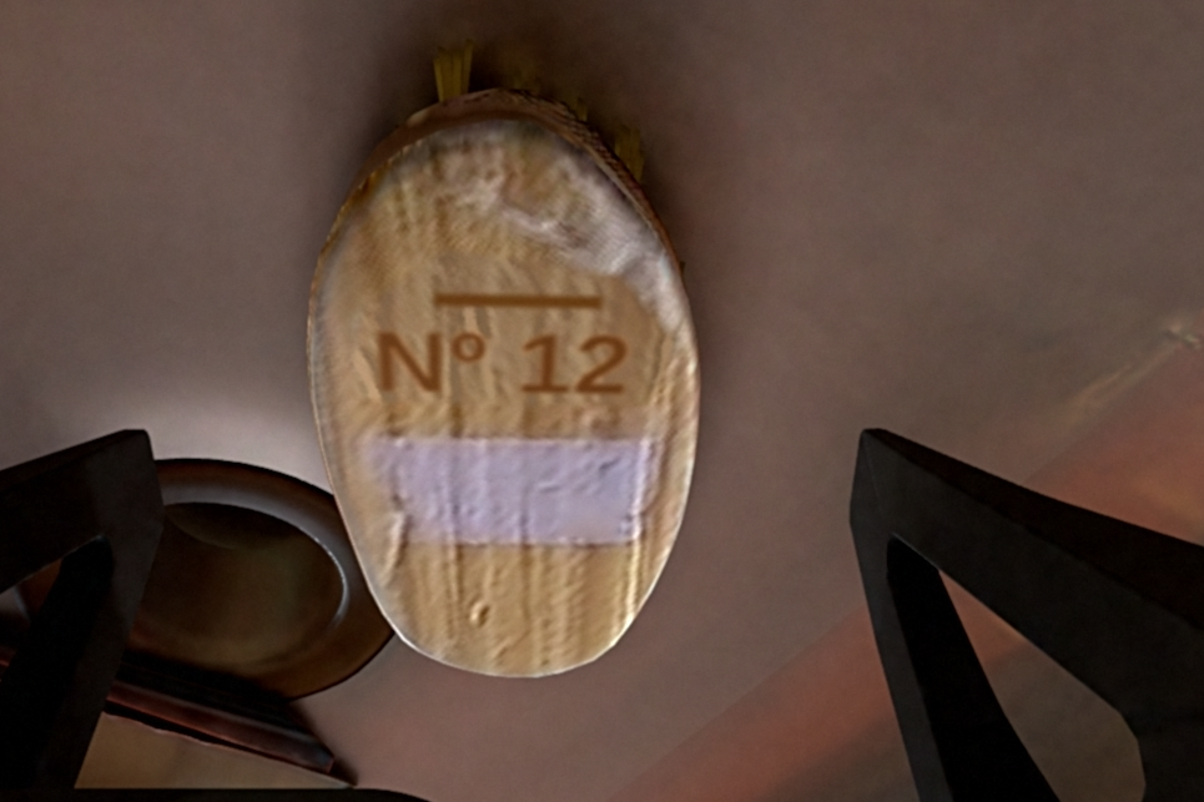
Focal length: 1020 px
I'm about to grab the wooden oval scrub brush @ (464,266). How wide is it? I need it in centimeters. Answer in a sentence.

The wooden oval scrub brush @ (464,266) has a width of 6 cm.

Range to the wooden oval scrub brush @ (464,266)? I need it in centimeters. Answer in a sentence.

The distance between the lens and the wooden oval scrub brush @ (464,266) is 14 cm.

